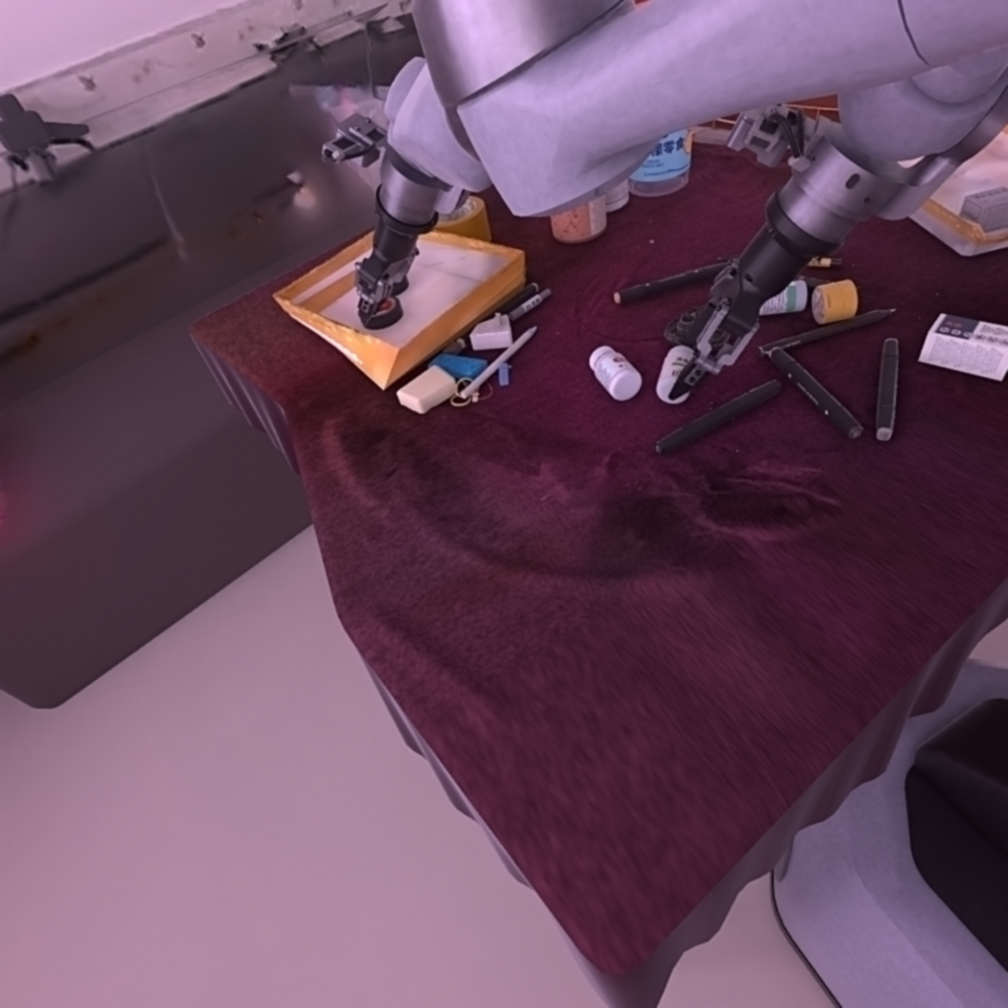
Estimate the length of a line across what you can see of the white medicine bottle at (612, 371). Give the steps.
Physical size ≈ 5.8 cm
Edge pixels: (598, 357), (635, 394)
Size in pixels = √((635 − 598)² + (394 − 357)²) = 52 px
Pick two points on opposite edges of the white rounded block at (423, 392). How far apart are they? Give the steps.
Physical size ≈ 6.4 cm
Edge pixels: (405, 405), (450, 375)
Size in pixels = √((450 − 405)² + (405 − 375)²) = 54 px
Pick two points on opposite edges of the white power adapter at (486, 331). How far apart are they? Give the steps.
Physical size ≈ 5.1 cm
Edge pixels: (470, 333), (510, 329)
Size in pixels = √((510 − 470)² + (333 − 329)²) = 40 px
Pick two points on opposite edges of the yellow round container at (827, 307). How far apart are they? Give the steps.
Physical size ≈ 3.9 cm
Edge pixels: (827, 284), (827, 322)
Size in pixels = 322 − 284 = 38 px
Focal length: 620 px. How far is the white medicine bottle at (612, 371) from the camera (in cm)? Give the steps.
Depth = focal length × physical size / size in pixels = 620 × 5.8 / 52 = 69.2 cm
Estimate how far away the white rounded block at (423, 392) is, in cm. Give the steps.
Depth = focal length × physical size / size in pixels = 620 × 6.4 / 54 = 73.5 cm
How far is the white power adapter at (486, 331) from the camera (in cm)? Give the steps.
Depth = focal length × physical size / size in pixels = 620 × 5.1 / 40 = 79.0 cm
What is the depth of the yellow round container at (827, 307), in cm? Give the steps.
Depth = focal length × physical size / size in pixels = 620 × 3.9 / 38 = 63.6 cm
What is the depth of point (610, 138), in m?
0.26
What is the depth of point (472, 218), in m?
0.93
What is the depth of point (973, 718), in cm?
74.4
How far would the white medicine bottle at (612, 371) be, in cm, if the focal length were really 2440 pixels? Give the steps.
Depth = focal length × physical size / size in pixels = 2440 × 5.8 / 52 = 272.2 cm
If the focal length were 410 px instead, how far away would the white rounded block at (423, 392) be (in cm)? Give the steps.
Depth = focal length × physical size / size in pixels = 410 × 6.4 / 54 = 48.6 cm
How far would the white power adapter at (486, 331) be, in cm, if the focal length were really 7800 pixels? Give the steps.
Depth = focal length × physical size / size in pixels = 7800 × 5.1 / 40 = 994.5 cm
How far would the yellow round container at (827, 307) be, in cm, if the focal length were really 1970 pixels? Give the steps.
Depth = focal length × physical size / size in pixels = 1970 × 3.9 / 38 = 202.2 cm
